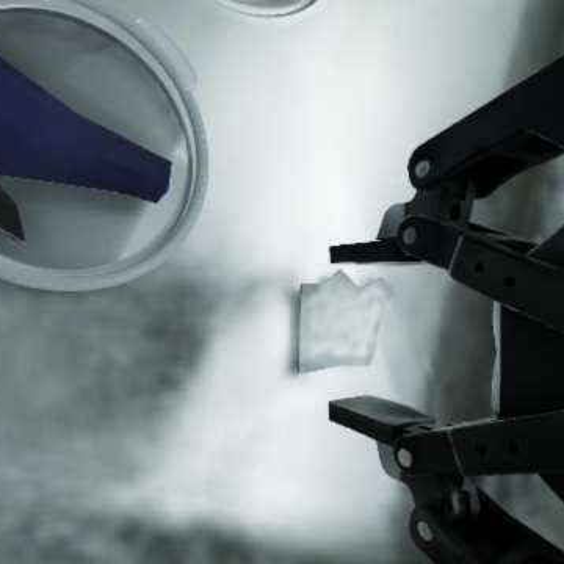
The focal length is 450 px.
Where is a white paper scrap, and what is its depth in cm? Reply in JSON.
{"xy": [351, 312], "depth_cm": 20.7}
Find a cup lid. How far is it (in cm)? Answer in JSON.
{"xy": [115, 184], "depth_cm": 14.4}
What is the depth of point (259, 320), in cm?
18.5
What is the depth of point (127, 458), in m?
0.15
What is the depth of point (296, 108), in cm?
19.4
